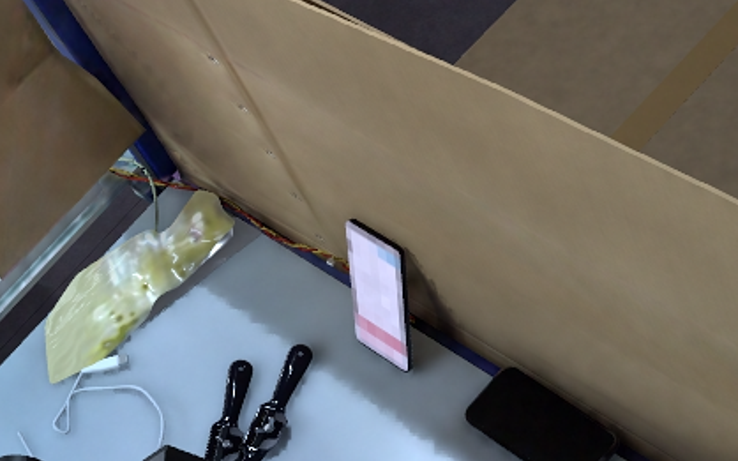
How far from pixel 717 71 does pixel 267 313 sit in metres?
0.76

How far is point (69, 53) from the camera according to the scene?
2.06 metres

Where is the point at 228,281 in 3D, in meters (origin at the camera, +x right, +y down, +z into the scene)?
(-0.157, 0.057, 2.131)

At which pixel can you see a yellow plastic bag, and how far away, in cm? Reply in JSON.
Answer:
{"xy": [108, 318], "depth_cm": 213.2}

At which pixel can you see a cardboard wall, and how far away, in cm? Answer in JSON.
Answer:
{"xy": [256, 99], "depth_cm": 183.8}

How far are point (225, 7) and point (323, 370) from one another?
0.49m

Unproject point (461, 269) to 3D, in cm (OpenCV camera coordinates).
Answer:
(8.8, 3.7, 180.8)

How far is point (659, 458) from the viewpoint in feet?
6.00

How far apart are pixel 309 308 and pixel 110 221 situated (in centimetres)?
124.5

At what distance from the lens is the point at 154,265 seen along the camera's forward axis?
2.15 meters

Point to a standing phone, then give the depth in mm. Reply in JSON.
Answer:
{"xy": [375, 327], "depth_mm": 1980}

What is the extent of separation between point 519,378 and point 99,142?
559mm

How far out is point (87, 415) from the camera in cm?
208.8

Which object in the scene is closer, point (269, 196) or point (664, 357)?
point (664, 357)

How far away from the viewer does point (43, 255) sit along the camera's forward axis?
2.24 metres

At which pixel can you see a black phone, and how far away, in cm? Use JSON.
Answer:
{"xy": [576, 451], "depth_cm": 185.6}

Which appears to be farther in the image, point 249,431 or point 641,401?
point 249,431

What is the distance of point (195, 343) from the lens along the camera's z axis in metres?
2.10

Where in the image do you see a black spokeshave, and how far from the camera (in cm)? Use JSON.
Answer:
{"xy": [271, 415], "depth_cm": 199.2}

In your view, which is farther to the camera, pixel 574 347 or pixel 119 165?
pixel 119 165

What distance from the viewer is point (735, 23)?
251.9 centimetres

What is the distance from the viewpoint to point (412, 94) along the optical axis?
1528mm
